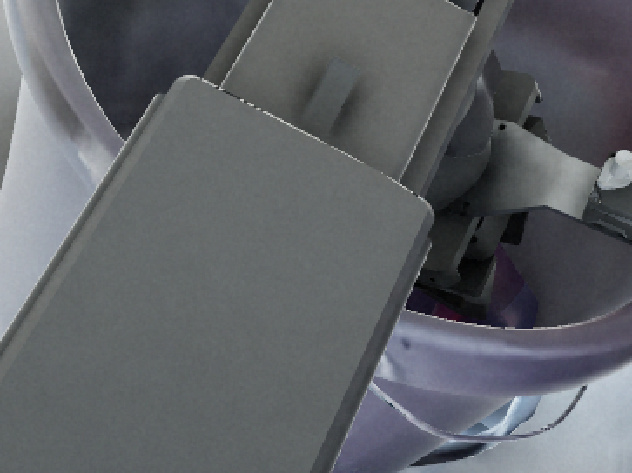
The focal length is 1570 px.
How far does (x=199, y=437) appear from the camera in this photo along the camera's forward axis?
373 mm

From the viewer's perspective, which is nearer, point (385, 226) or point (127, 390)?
point (127, 390)

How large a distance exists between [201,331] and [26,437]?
51 mm

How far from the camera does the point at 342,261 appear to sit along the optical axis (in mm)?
410

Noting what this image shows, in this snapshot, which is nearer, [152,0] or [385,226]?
[385,226]

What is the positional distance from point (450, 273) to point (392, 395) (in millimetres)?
63

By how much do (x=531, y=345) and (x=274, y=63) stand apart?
16.1 cm

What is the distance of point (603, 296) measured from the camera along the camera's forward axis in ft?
2.314

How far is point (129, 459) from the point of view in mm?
365

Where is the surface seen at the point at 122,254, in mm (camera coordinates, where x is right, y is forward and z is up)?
(-48, 391, -5)

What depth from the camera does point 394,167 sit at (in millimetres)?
474

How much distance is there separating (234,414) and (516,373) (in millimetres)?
209

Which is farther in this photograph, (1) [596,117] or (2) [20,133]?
(1) [596,117]

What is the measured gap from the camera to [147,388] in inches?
14.77

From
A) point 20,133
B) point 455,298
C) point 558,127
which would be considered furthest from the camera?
point 558,127

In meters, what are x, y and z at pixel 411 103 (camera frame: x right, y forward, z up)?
(0.030, 0.489, 0.041)

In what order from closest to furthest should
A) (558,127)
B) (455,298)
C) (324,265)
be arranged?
(324,265), (455,298), (558,127)

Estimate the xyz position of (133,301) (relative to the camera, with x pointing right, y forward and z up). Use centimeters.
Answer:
(-4.4, 38.6, -1.6)

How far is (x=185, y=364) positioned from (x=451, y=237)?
0.918ft

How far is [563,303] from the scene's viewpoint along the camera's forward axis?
74.3 cm

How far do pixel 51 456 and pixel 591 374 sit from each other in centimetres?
28.0

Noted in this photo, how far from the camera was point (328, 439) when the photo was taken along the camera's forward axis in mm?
384

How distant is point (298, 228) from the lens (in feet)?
1.350
